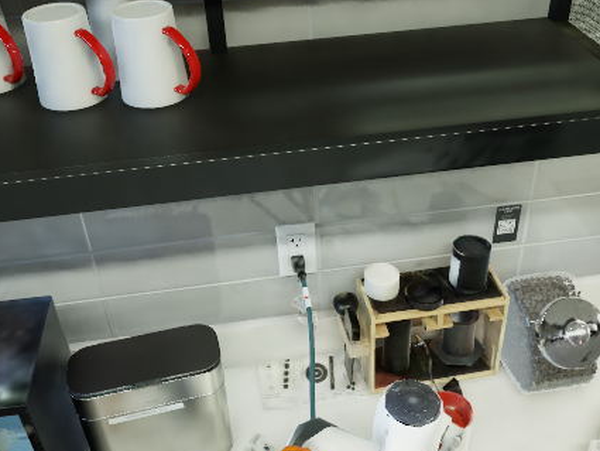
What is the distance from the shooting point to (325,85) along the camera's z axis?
93.2 centimetres

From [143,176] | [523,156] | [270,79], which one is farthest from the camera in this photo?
[270,79]

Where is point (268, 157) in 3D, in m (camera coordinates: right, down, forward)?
(-0.035, -0.075, 0.789)

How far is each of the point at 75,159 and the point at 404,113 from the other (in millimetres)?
388

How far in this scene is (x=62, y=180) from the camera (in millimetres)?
769

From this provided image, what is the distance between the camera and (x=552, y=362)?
122.5 cm

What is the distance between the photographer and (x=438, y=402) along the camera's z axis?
831 millimetres

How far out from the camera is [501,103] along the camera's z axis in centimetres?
86.4

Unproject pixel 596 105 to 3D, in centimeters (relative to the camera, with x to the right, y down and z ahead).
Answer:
(35.8, -14.4, 85.0)

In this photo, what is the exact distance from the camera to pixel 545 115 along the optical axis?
2.738 ft

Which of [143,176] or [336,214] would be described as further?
[336,214]

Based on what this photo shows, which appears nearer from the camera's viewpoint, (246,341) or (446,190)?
(446,190)

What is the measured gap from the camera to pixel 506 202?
1.301 metres

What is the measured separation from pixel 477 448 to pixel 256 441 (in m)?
0.395

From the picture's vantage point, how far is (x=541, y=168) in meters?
1.269

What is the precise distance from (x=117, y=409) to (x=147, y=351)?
0.104 meters

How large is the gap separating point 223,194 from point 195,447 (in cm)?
58.4
